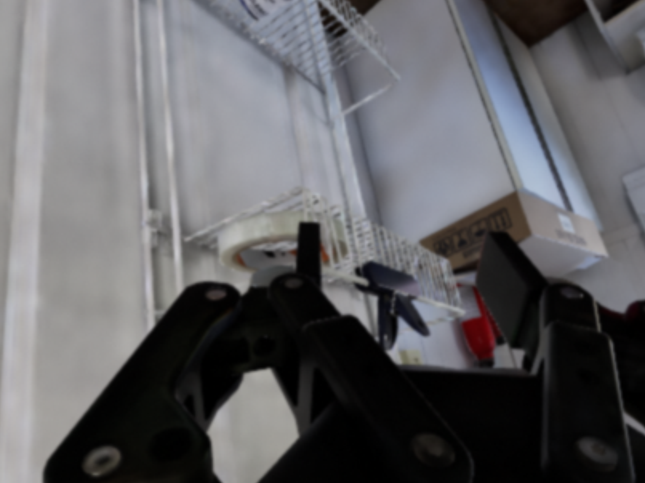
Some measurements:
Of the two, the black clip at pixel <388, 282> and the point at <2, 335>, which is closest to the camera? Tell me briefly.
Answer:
That's the point at <2, 335>.
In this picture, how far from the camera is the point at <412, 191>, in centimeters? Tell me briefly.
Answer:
133.7 centimetres from the camera.
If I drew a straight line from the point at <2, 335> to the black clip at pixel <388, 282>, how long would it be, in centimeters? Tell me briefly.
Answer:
About 24.4 centimetres apart.
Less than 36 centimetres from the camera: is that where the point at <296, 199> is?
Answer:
No
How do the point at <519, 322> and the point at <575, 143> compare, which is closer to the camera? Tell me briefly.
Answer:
The point at <519, 322> is the nearer one.
